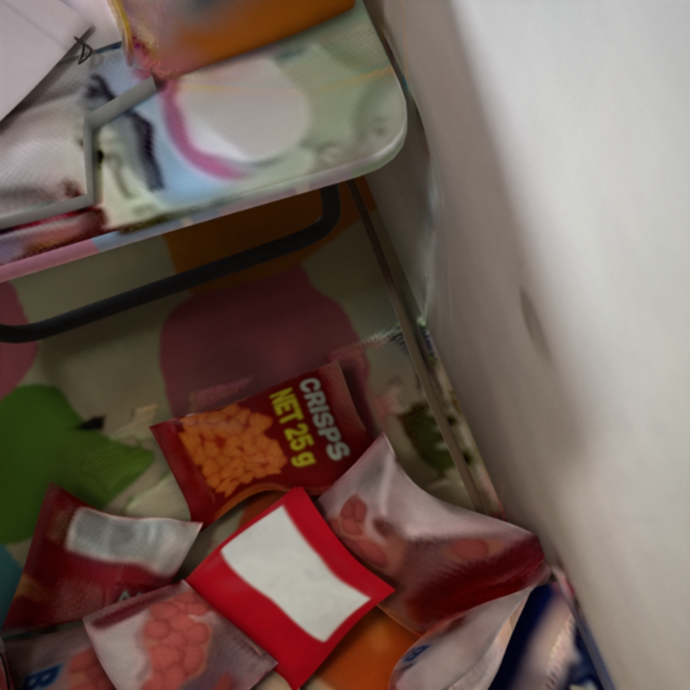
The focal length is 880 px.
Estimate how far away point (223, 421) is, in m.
0.48
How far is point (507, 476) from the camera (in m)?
0.45
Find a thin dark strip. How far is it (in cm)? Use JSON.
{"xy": [414, 353], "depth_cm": 50.3}
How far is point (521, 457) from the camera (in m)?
0.40
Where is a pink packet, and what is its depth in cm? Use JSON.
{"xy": [144, 630], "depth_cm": 43.8}
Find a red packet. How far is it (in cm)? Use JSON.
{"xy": [59, 589], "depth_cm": 46.7}
